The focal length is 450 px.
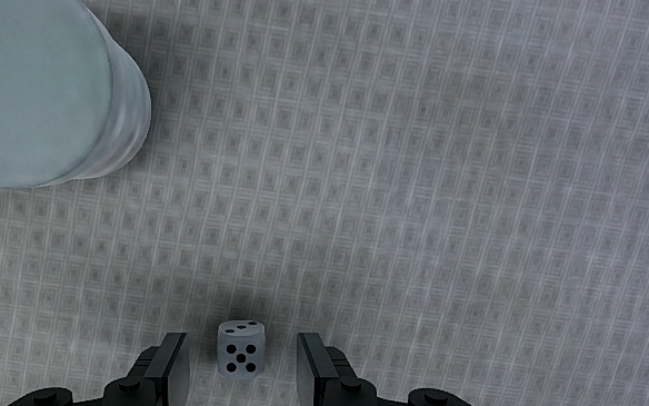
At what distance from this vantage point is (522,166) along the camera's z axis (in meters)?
0.177

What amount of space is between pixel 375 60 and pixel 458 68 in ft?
0.095

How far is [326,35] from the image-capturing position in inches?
6.36

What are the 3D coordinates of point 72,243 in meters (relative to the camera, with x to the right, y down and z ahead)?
(-0.092, 0.014, 0.151)

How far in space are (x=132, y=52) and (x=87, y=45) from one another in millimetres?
54

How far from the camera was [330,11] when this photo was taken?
0.161 metres

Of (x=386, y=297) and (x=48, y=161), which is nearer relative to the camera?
(x=48, y=161)

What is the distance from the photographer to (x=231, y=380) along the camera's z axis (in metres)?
0.165

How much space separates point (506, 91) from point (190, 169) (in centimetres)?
11.4

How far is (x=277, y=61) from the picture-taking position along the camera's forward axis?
15.9cm

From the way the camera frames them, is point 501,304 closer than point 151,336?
No

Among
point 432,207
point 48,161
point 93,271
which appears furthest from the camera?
point 432,207

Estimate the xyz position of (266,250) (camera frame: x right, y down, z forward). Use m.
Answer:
(-0.022, 0.018, 0.164)

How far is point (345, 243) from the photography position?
0.552 ft

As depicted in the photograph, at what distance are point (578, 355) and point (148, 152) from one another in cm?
17.9

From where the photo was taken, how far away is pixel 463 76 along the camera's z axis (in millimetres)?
171

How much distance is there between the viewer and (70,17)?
98mm
